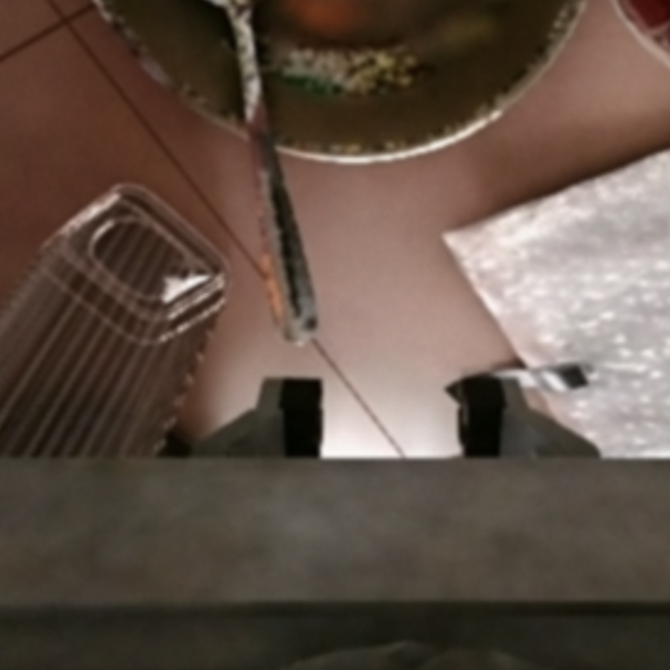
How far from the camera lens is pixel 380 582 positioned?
0.409 feet

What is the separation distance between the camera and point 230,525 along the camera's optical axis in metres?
0.137

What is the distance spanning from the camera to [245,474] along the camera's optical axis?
149 millimetres

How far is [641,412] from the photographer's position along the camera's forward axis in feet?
1.241

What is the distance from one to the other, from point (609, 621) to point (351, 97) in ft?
0.689

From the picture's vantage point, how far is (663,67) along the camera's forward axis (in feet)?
0.859

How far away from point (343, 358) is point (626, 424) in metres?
0.143

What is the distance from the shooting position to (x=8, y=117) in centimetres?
33.6

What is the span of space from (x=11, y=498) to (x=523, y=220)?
0.220 m

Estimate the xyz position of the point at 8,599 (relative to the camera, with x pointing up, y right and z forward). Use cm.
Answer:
(-3.9, -4.8, 12.4)

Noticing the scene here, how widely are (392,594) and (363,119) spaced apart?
0.635 ft

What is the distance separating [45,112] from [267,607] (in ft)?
0.892

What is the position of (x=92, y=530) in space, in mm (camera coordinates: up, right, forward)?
(-32, -40, 137)

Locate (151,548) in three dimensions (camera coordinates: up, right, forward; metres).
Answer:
(-0.034, -0.029, 0.133)

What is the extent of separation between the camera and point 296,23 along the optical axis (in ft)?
0.909

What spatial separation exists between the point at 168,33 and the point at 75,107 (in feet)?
0.255

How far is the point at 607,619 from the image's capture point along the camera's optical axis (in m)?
0.120

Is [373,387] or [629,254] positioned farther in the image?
[373,387]

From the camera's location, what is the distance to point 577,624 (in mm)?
119
